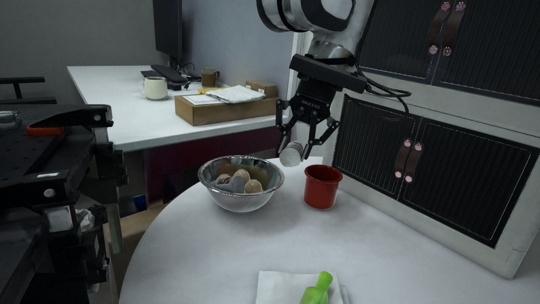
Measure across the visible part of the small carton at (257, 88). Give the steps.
Actual span: about 15.0 cm
Edge pixels: (245, 85), (276, 93)
Apparent span = sqrt((276 - 245)^2 + (93 - 85)^2) = 32 px
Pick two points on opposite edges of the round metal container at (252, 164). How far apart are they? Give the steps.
Actual span: about 17.3 cm
Edge pixels: (202, 183), (282, 183)
Apparent span = 282 - 202 = 80 px
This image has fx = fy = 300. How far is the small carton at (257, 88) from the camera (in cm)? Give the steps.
Distance from the camera = focal length * actual span / apparent span = 300 * 15.0 / 32 = 140.6 cm
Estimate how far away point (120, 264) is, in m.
0.973
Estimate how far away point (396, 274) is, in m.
0.538
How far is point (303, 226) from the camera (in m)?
0.647
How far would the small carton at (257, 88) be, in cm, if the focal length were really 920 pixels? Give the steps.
Distance from the camera = focal length * actual span / apparent span = 920 * 15.0 / 32 = 431.2 cm
